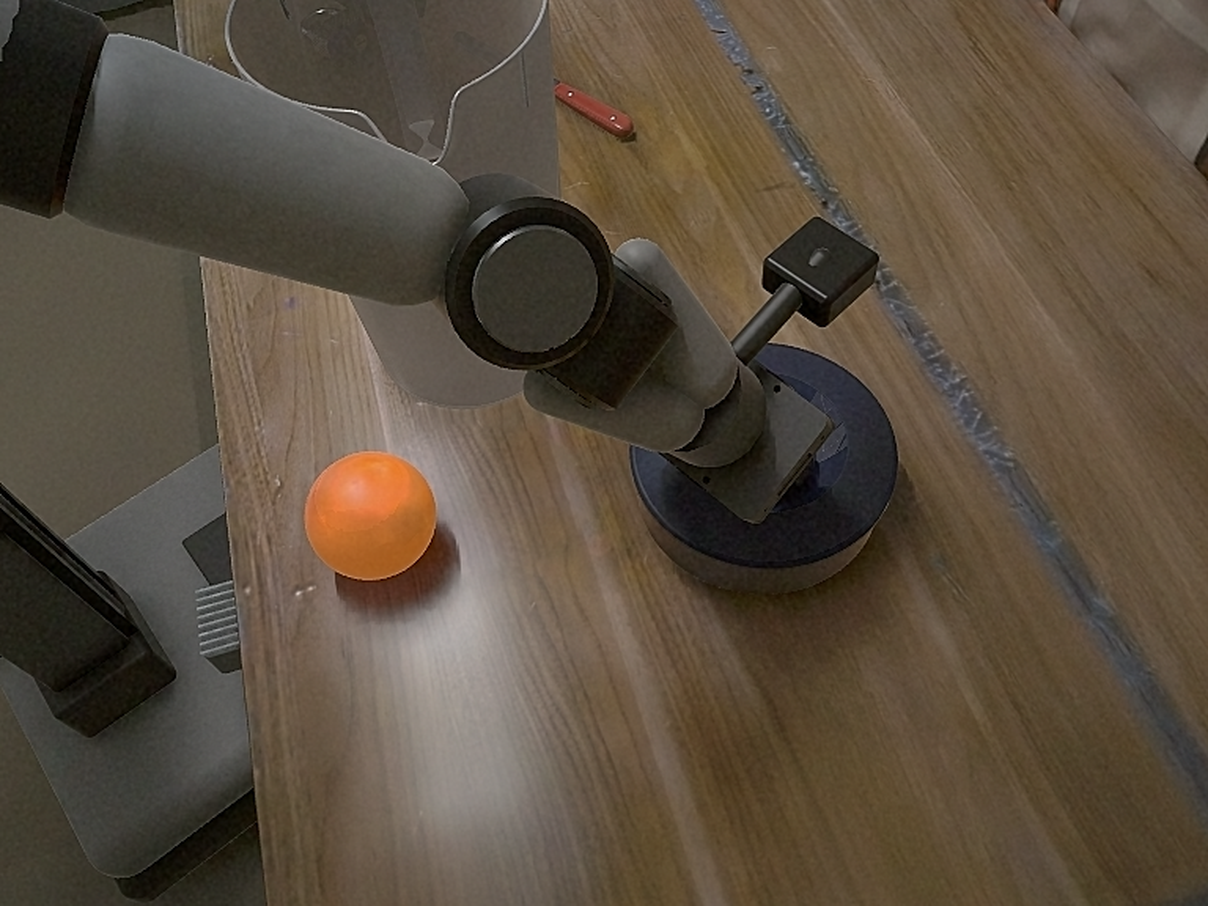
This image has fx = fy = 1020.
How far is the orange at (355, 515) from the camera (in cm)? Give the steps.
Real span ~ 7.4 cm
Edges: (305, 515), (435, 515)
Span in the image = 435 - 305 = 130 px
Distance = focal length * real span / span in the image = 1020 * 7.4 / 130 = 58.1 cm
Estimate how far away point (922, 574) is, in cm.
60.6
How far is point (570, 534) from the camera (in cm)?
63.6
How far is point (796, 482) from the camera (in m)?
0.61
